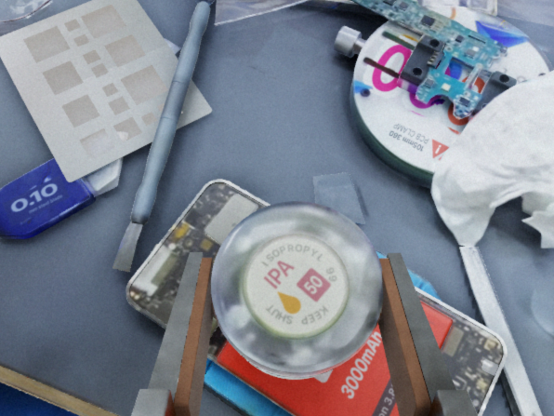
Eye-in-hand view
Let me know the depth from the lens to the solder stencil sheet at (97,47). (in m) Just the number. 0.261
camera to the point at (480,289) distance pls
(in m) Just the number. 0.214
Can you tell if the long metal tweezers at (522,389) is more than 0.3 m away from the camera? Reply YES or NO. NO.
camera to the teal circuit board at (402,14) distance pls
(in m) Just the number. 0.249
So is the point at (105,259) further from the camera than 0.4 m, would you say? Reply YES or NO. NO.
